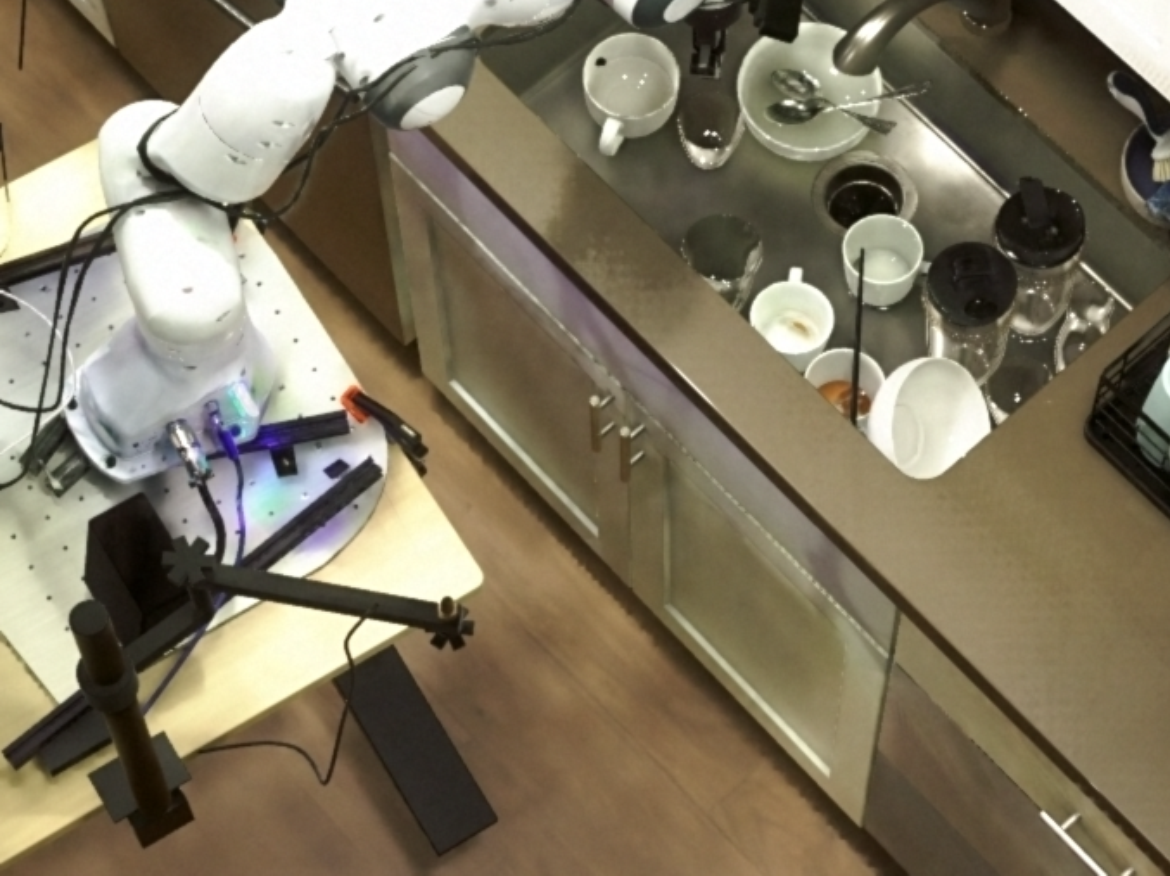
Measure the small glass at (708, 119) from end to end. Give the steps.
Physical size: about 7.8 cm
Edge pixels: (696, 95), (727, 157)
Apparent size = sqrt((727 - 696)^2 + (157 - 95)^2) = 69 px
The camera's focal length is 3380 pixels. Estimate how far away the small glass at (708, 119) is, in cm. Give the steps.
Distance = focal length * physical size / apparent size = 3380 * 7.8 / 69 = 382.1 cm
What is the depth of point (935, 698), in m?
3.56
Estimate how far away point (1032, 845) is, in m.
3.62
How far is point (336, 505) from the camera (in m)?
3.51
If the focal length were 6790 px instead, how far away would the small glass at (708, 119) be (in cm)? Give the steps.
Distance = focal length * physical size / apparent size = 6790 * 7.8 / 69 = 767.6 cm
